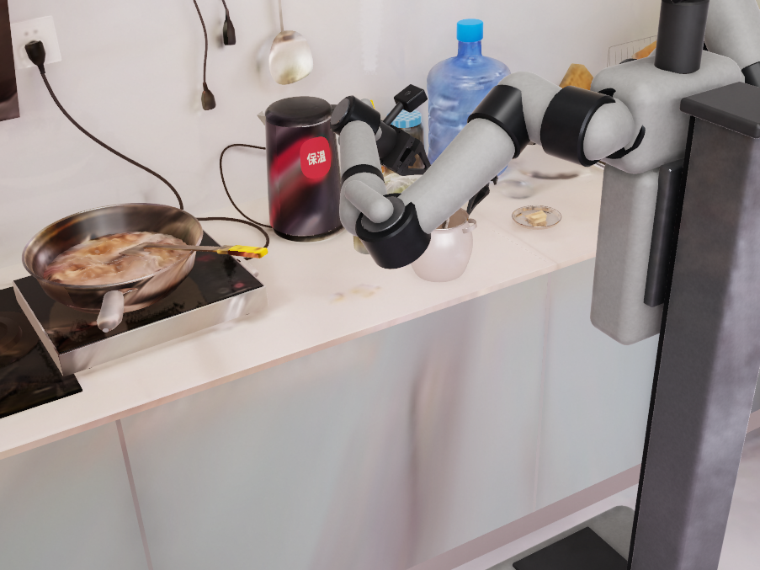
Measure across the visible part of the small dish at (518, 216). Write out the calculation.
Real span ≈ 10.0 cm
Opposite edges: (511, 217), (562, 217)
Span in pixels = 562 - 511 = 51 px
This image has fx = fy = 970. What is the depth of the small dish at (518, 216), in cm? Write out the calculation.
Distance = focal length · real span / span in pixels = 970 · 10.0 / 51 = 190.2 cm
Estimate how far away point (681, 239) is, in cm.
134.2
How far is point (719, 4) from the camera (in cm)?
138.8
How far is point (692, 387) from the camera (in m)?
1.411
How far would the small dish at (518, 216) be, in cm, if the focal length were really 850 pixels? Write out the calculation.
Distance = focal length · real span / span in pixels = 850 · 10.0 / 51 = 166.7 cm
